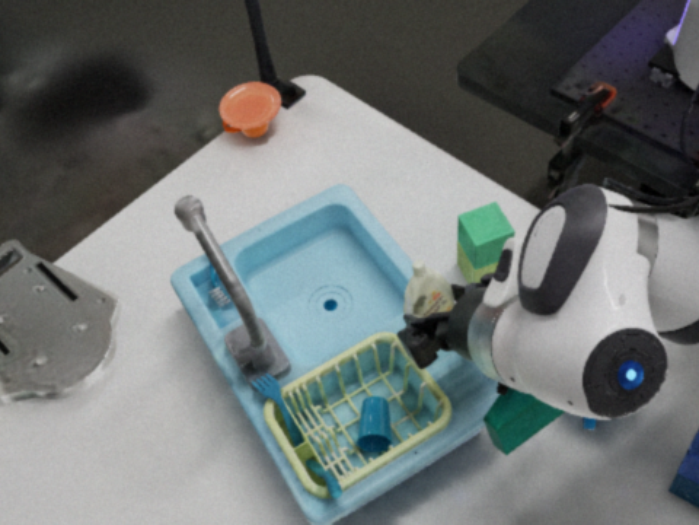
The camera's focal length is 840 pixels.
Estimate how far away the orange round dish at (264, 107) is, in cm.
133.6
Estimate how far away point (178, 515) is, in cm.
99.5
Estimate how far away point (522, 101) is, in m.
1.169
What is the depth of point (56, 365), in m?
1.106
